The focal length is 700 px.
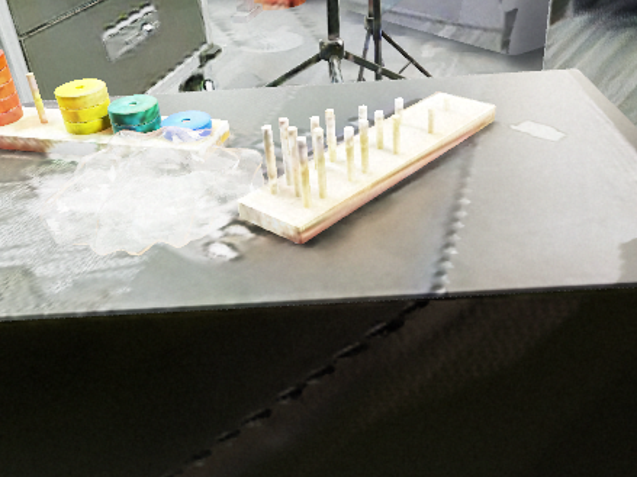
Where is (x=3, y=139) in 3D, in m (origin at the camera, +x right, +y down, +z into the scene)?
(-0.238, -0.075, 0.542)

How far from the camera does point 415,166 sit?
0.467m

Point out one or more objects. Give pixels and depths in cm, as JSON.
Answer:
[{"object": "yellow disc", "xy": [84, 99], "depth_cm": 51.5}, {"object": "wooden pegboard", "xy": [298, 218], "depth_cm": 40.5}, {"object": "stacking board", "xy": [38, 138], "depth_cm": 53.1}]

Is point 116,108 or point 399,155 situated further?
point 116,108

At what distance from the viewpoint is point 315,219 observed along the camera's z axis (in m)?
0.405

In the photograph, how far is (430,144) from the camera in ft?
1.559

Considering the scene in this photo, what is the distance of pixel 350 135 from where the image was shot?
421 millimetres

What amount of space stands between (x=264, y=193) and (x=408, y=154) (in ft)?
0.336

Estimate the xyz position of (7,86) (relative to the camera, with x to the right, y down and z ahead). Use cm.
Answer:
(-23.6, -11.6, 54.7)

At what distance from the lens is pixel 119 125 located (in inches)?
20.24

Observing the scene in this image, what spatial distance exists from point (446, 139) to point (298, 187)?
0.125 metres

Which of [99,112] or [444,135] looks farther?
[99,112]

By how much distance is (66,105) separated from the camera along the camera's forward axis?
1.696 ft

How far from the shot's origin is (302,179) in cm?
40.3

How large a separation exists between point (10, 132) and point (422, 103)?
314 millimetres

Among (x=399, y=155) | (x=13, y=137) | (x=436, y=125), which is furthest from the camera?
(x=13, y=137)

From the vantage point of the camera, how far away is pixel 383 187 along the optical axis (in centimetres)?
44.7
